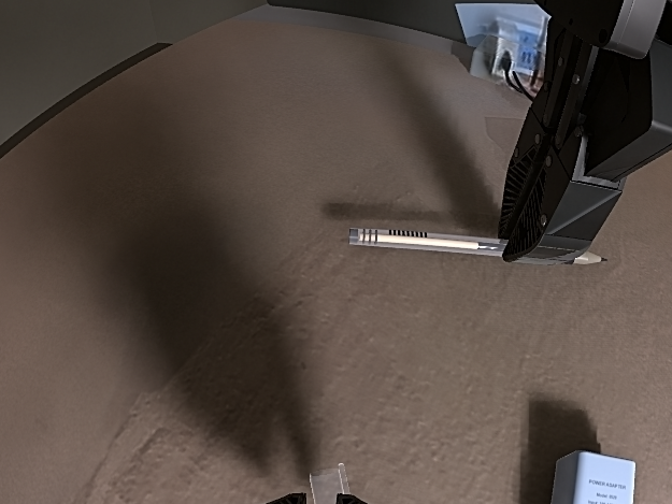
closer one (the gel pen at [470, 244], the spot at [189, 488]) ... The spot at [189, 488].
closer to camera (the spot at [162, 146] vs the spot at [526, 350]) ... The spot at [526, 350].
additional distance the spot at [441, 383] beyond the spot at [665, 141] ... 8.2 cm.
